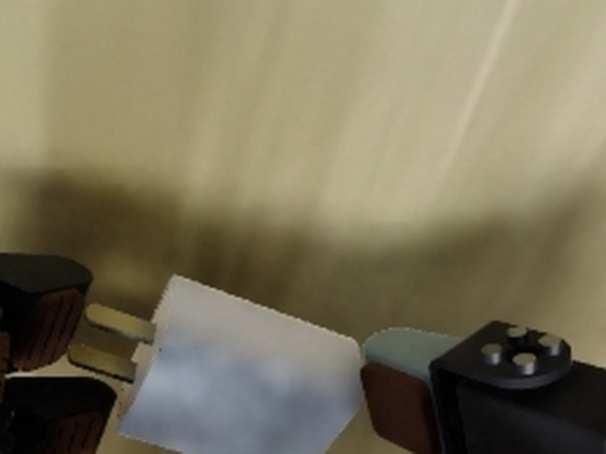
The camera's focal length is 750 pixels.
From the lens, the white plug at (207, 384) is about 6 in away.
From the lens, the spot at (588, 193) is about 7 in away.
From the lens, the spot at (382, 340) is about 6 in away.
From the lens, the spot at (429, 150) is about 7 in away.
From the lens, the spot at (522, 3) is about 6 in away.
